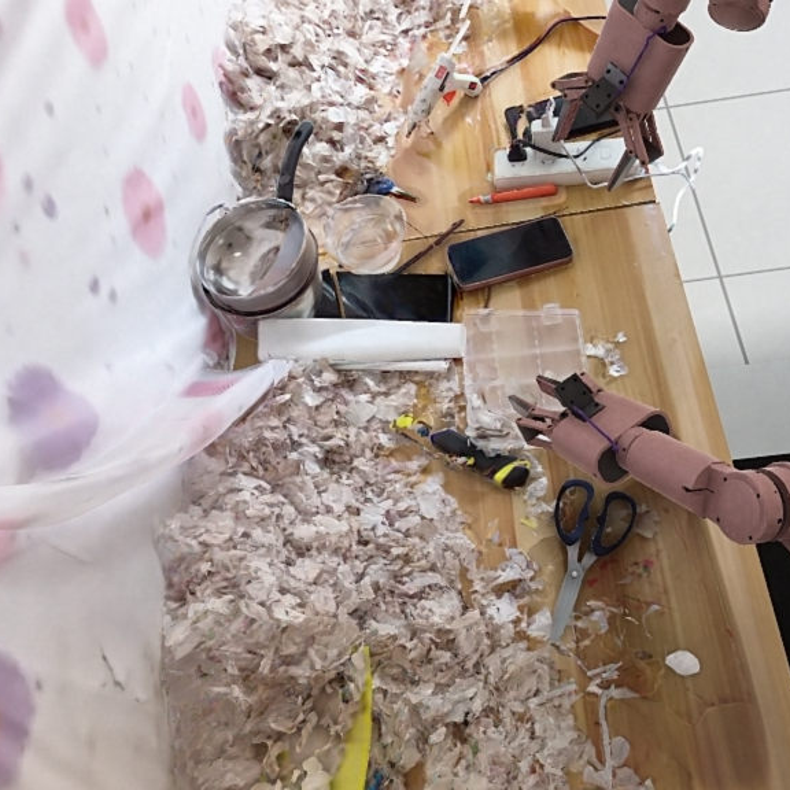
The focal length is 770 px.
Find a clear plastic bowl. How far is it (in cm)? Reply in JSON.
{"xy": [361, 244], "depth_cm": 107.3}
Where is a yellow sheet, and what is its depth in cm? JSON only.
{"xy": [329, 768], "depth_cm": 73.3}
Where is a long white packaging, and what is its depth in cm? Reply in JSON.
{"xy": [384, 354], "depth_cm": 95.6}
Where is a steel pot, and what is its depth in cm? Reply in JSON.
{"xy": [261, 251], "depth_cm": 97.5}
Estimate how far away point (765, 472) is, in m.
0.592
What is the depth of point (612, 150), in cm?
106.1
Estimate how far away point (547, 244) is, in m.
1.028
